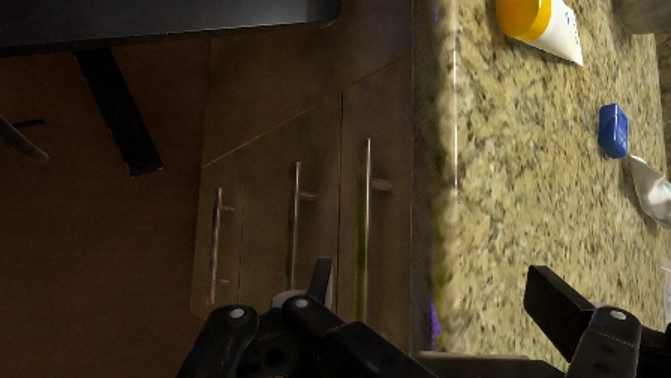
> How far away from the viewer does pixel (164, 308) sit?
865 millimetres
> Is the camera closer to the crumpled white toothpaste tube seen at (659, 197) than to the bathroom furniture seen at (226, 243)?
yes
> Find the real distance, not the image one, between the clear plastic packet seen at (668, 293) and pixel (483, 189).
449 millimetres
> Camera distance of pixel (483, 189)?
236 millimetres
